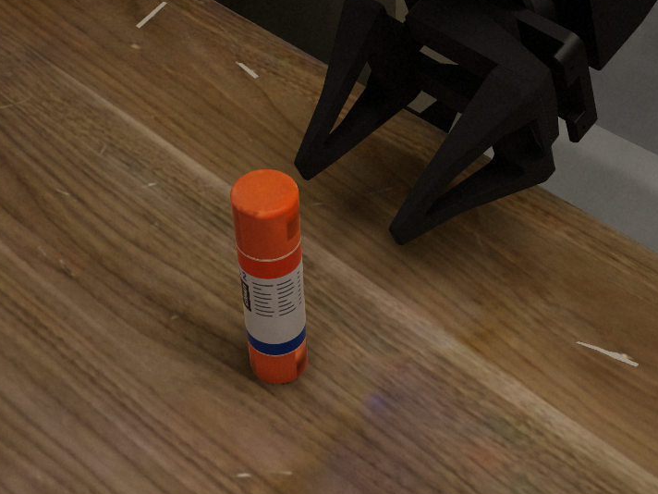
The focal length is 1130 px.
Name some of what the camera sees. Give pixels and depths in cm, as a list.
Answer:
- orange glue stick (274, 345): 48.1 cm

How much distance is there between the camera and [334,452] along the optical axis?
1.563ft

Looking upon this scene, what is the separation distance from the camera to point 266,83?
648 mm

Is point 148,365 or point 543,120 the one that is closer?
point 543,120

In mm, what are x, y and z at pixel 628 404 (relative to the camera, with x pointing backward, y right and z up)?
(-490, 129, -68)

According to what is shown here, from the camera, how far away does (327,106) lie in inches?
19.21

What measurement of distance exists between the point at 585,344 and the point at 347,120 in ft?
0.485

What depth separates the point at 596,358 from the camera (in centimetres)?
50.8

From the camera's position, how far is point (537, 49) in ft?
1.541

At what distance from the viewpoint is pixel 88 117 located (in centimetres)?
63.2

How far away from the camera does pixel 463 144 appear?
452 mm

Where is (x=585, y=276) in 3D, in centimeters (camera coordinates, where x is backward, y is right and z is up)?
(-54.2, 12.2, -1.4)

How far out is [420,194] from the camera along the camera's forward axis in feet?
1.506

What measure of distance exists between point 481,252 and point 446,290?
0.031m

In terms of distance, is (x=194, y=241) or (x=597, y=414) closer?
(x=597, y=414)

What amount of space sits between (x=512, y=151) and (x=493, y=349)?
0.306 ft

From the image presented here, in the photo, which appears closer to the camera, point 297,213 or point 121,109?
point 297,213

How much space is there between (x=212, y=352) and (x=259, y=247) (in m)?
0.095
